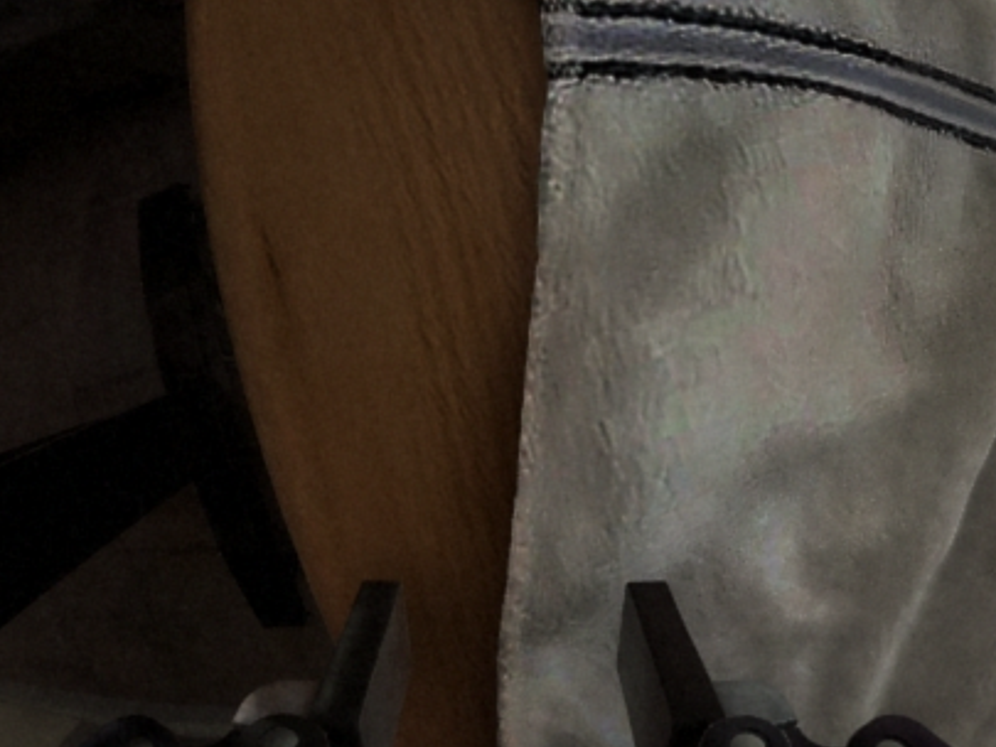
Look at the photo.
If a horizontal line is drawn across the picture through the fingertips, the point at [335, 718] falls below it.
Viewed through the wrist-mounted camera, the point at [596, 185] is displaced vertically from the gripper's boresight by 8.1 centimeters up.
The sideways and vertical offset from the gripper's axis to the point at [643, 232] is 2.3 centimeters to the right and 7.2 centimeters up.
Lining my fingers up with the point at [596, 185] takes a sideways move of 1.5 centimeters to the right.
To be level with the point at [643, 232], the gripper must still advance 1.0 centimeters.
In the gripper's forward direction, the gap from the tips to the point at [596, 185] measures 1.5 centimeters.
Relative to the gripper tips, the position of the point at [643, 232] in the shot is higher.
